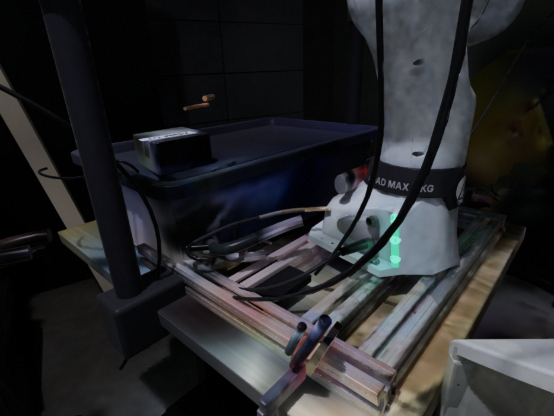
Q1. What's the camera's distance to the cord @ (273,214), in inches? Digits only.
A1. 21.5

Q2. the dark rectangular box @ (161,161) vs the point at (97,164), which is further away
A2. dark rectangular box @ (161,161)

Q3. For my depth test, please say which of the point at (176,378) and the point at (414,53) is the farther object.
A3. point at (176,378)

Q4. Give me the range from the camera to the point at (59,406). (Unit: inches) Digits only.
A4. 47.4

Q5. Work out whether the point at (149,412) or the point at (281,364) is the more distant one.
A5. point at (149,412)

